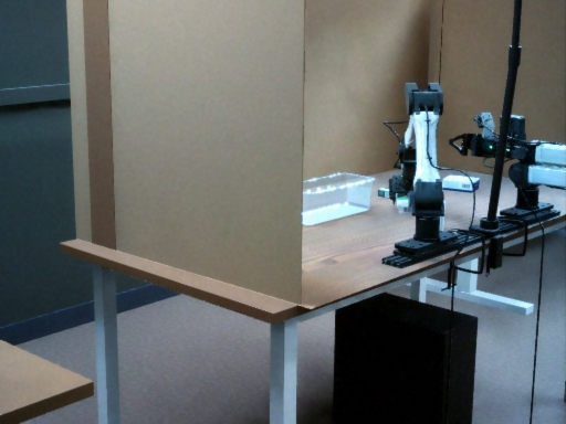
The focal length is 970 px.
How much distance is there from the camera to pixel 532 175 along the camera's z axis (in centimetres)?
278.4

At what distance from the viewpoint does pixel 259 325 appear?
4.114 meters

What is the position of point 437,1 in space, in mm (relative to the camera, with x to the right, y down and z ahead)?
(575, -785, 3613)

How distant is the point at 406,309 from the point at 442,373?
0.255 meters

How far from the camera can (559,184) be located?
8.976 feet

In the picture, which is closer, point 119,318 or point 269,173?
point 269,173

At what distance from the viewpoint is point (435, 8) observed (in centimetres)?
362.3

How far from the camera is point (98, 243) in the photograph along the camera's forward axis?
2.564 m

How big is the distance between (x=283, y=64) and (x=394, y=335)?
48.58 inches

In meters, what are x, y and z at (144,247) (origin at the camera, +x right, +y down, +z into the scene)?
(-0.350, 0.091, 2.442)

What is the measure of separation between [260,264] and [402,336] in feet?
3.073

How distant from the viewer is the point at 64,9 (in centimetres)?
377.4

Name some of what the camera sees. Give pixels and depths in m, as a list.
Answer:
- clear plastic container (344, 194): 2.864 m

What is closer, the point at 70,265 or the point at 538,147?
the point at 538,147

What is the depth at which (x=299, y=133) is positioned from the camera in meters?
2.030

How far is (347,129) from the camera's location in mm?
3391

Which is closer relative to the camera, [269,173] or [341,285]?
[269,173]

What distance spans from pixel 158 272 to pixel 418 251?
2.111 ft
